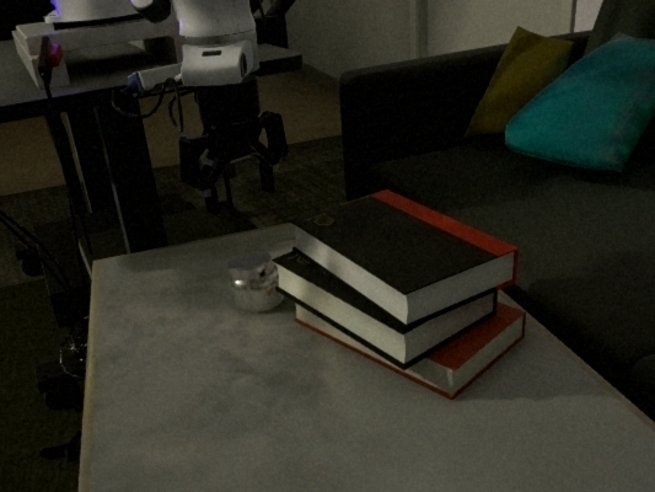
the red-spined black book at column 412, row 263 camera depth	69 cm
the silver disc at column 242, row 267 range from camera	86 cm
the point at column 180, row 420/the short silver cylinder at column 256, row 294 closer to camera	the point at column 180, row 420
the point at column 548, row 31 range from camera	207 cm
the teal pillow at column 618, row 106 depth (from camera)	119 cm
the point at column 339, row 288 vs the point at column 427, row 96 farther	the point at column 427, row 96
